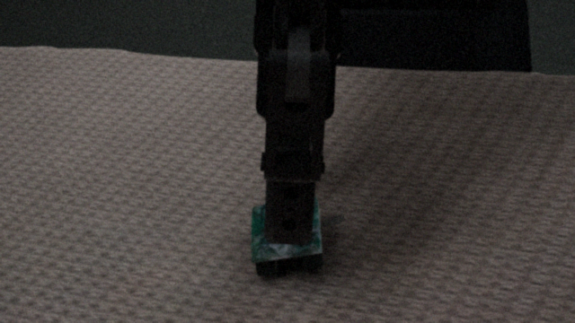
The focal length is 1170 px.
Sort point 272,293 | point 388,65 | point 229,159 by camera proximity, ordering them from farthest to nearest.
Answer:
point 388,65 > point 229,159 > point 272,293

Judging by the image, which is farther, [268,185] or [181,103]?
[181,103]

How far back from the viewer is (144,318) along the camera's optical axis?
557mm

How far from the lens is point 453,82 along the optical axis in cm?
72.6

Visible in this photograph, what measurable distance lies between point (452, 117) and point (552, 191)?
0.106 meters

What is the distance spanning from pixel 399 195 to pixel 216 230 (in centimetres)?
9.8

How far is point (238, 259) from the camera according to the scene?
589 mm

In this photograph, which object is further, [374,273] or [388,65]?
[388,65]

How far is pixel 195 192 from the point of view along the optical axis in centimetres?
65.7

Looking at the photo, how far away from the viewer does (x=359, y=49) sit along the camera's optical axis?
87.0cm

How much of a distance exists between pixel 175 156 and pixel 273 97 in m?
0.236

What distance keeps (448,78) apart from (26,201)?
268 millimetres

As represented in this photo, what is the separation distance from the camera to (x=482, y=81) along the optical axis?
2.362 feet

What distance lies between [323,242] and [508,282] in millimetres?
100

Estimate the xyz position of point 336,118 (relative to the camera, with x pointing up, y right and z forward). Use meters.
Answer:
(0.026, 0.030, 0.708)

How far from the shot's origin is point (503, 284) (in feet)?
1.744

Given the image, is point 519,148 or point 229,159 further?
point 229,159

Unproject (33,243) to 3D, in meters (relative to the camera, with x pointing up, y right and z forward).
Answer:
(-0.045, -0.138, 0.636)

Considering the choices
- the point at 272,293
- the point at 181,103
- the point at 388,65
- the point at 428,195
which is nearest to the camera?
the point at 272,293

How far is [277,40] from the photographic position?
490mm

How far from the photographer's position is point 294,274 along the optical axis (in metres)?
0.568

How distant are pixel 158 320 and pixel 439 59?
0.371 meters

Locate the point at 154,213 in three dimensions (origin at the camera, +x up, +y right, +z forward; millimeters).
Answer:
(-28, -73, 644)
